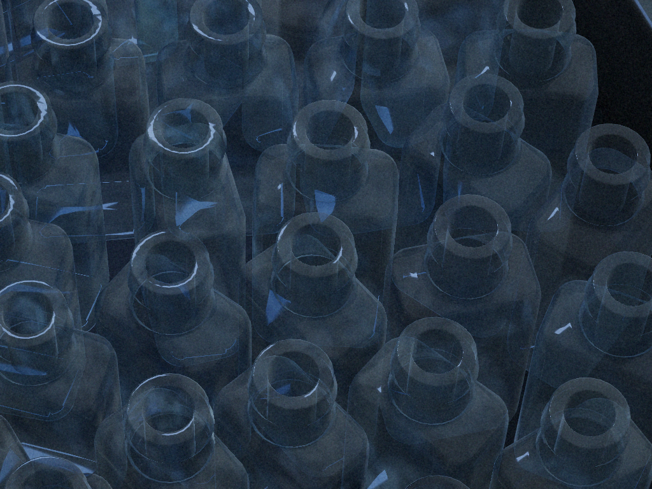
[request] Please tell me the depth of point (x=617, y=58) as seen from the camera. (Unit: inches) Roughly is fine.
[reply] 24
[request] What depth would a depth sensor at the camera report for point (x=612, y=46)? (Unit: inches) Roughly is fine.
[reply] 24
[request] Say whether point (x=634, y=41) is located less than 53 inches from the camera that shot this. Answer yes or no.
[reply] yes
[request] Check: point (x=621, y=16) nearer than 30 inches to camera? Answer yes or no.
[reply] yes
[request] Find the distance between point (x=611, y=122) and the camera. (Unit: inches) Roughly is fine.
[reply] 24
